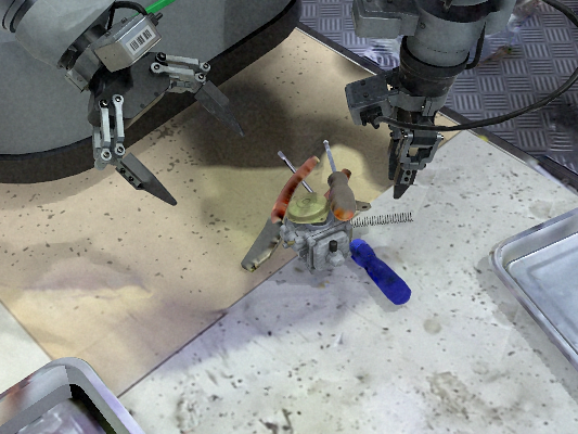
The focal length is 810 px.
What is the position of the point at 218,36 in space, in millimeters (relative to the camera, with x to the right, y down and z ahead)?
(-93, -237, 1065)

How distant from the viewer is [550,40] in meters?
1.219

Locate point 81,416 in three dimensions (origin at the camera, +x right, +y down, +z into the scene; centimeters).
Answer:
(-21.3, 20.5, 83.5)

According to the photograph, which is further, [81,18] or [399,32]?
[399,32]

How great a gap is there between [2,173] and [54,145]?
0.251 ft

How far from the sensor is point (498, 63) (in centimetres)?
118.8

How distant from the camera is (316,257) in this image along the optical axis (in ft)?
2.949

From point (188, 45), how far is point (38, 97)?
0.685 feet

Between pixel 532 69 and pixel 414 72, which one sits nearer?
pixel 414 72

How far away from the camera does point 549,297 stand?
90.4 centimetres

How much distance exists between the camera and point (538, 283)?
918mm

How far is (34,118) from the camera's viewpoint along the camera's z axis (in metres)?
0.934

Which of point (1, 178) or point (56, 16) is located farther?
point (1, 178)

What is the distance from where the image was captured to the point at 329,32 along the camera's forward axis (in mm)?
1260

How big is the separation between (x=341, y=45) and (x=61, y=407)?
0.683 metres

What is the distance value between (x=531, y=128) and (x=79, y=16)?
647mm

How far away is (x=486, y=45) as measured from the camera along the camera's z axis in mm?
1219
